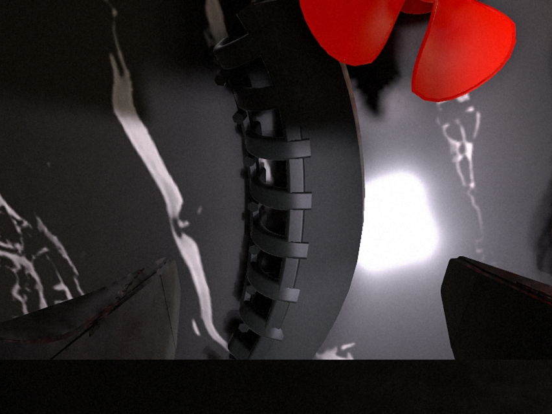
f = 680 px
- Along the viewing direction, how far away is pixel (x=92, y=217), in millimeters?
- Pixel (x=92, y=217) sits about 194 mm away.
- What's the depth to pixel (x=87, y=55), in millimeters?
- Looks like 175 mm.
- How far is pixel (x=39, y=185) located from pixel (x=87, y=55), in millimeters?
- I'd say 40 mm.
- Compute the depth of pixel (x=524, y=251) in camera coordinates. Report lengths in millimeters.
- Approximately 200 mm.
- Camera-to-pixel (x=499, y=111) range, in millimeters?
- Roughly 183 mm from the viewpoint.
